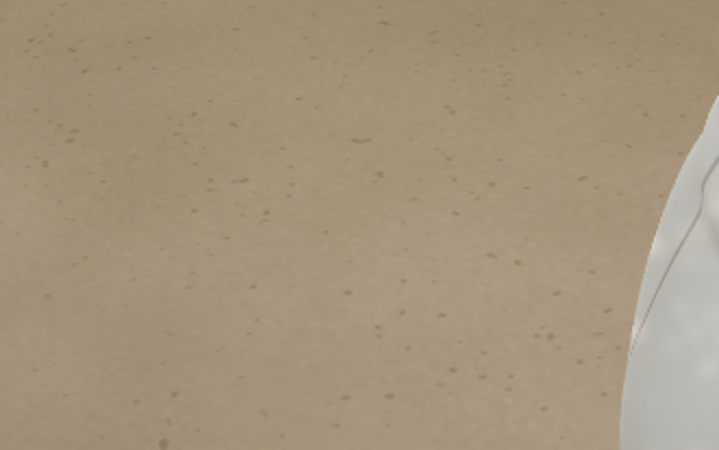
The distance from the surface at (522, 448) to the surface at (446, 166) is 0.6 meters.
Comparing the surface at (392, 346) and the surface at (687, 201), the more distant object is the surface at (392, 346).
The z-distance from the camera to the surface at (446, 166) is 2.2 meters.
